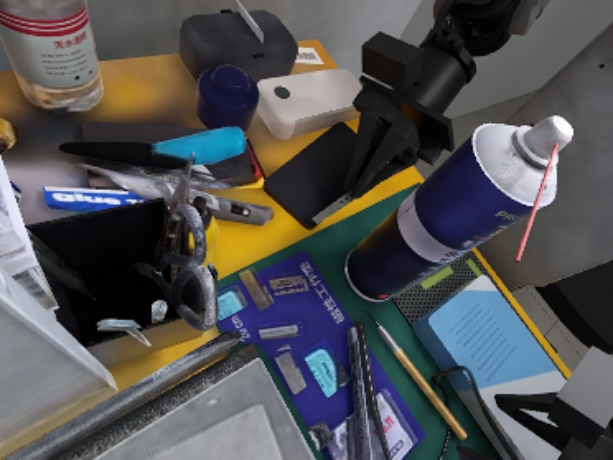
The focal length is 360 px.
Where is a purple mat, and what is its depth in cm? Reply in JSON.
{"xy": [317, 409], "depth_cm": 30.2}
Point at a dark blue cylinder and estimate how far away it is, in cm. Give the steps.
Position in the image: (229, 94)
Edge pixels: (196, 94), (258, 100)
Span in the image = √((258 - 196)² + (100 - 94)²) = 62 px
Real span ≈ 6.4 cm
Distance = focal length × real span / span in the image = 360 × 6.4 / 62 = 37.2 cm
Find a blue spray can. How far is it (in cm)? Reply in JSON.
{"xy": [500, 193], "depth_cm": 21.0}
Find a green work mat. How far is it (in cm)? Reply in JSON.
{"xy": [338, 236], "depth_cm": 39.6}
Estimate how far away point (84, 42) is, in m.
0.305
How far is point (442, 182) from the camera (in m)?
0.242
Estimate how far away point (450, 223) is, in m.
0.244
